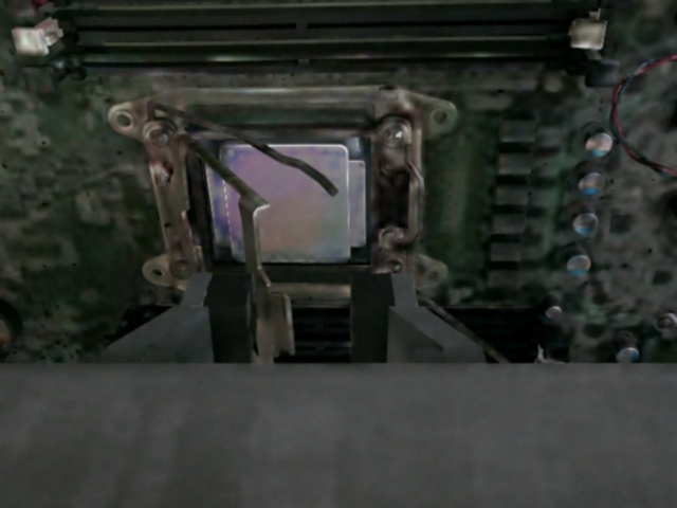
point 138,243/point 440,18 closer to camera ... Point 440,18
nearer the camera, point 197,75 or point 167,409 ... Point 167,409
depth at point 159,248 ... 25 centimeters
